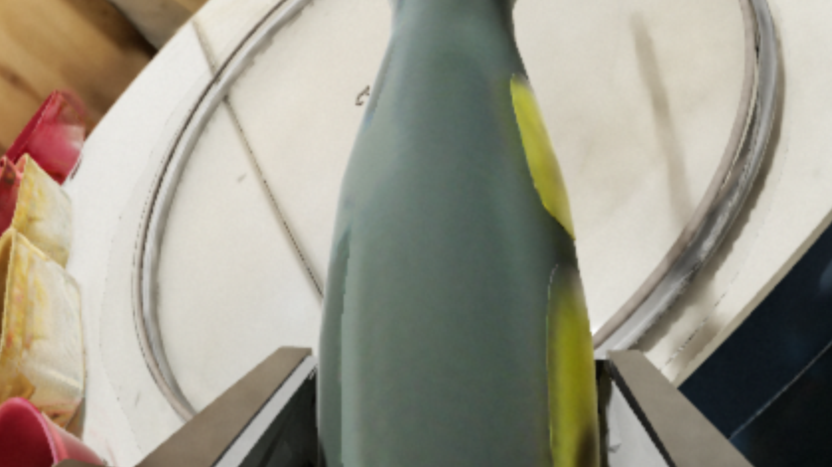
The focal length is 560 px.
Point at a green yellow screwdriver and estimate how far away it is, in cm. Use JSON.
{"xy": [497, 281], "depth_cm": 5.4}
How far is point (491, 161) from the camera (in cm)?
6.1
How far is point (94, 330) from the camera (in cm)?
34.1
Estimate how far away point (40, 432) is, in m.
0.27
